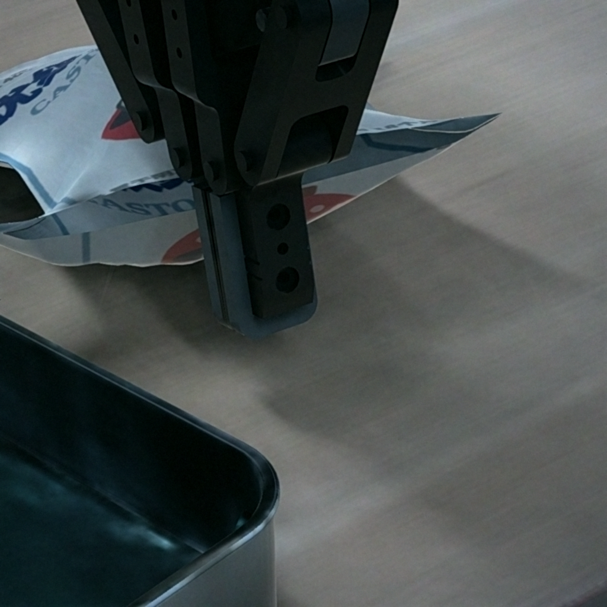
Which would the camera see as farther away: the surface at (117, 434) or the surface at (129, 134)? Answer in JSON.
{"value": "surface at (129, 134)"}
The surface at (314, 507) is how far from the camera, in centimetres? Answer in JSON.
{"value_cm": 53}
What distance is there between the surface at (265, 99) and the surface at (555, 558), in centimetres? Answer in JSON.
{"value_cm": 12}
Quick one: depth of the surface at (265, 99), in centimetres? Answer in JSON.
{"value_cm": 50}
Looking at this photo, what's the depth of the surface at (168, 231), in centimetres? Answer in JSON.
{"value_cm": 59}
How far does the surface at (555, 558) lie from the point of view of this shot, in centimetres? Answer in JSON.
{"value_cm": 51}
Find the distance between the surface at (129, 134) and the surface at (314, 507). (in centimetres) Answer in JSON.
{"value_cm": 12}
